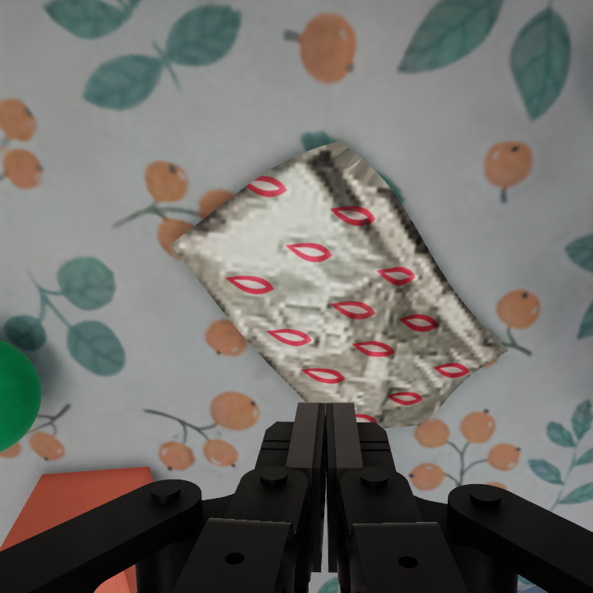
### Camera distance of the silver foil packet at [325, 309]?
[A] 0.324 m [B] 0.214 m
[A]

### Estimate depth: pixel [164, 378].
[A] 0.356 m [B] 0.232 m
[A]

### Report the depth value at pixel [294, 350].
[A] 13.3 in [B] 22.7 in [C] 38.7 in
[A]

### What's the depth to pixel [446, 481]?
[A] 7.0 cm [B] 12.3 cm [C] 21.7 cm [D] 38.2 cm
[D]

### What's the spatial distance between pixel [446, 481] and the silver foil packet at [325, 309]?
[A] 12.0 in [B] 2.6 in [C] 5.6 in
[C]

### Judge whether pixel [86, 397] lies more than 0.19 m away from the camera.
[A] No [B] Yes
[B]

